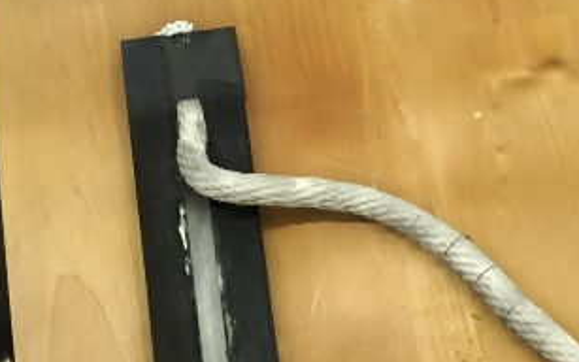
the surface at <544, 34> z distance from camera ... 143 cm
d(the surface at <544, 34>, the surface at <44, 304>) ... 34 cm
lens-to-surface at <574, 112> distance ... 140 cm
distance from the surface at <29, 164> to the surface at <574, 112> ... 32 cm
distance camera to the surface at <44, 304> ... 135 cm
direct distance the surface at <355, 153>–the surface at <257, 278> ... 11 cm
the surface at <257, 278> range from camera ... 133 cm
